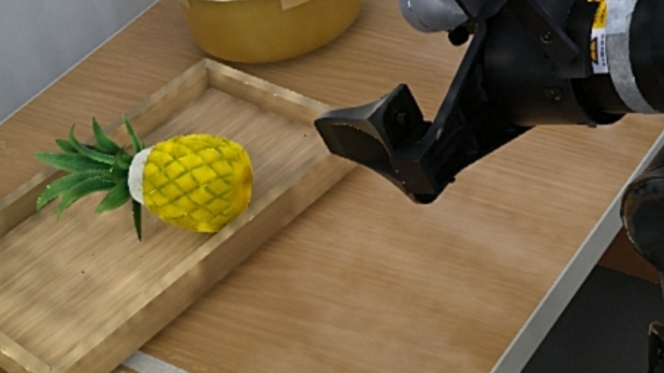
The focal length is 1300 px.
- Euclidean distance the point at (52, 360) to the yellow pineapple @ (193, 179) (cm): 12.8
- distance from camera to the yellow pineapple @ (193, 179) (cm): 75.9
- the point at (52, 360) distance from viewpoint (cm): 73.9
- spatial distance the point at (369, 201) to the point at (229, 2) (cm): 19.4
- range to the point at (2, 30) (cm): 92.8
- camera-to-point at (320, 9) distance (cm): 92.2
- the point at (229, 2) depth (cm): 90.5
